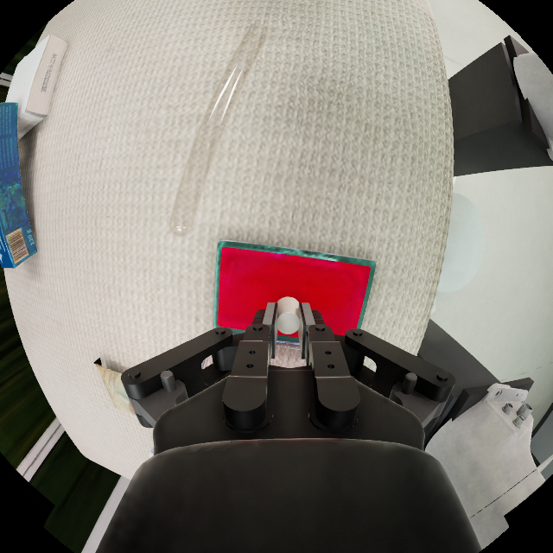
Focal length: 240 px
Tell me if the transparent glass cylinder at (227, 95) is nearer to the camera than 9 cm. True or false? false
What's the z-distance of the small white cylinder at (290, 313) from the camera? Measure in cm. roughly 14.8 cm
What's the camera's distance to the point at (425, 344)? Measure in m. roughly 0.363 m
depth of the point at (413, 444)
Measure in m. roughly 0.045 m
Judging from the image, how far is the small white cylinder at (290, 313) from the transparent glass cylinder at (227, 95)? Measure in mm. roughly 161 mm
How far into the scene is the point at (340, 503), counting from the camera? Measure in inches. roughly 0.7 in
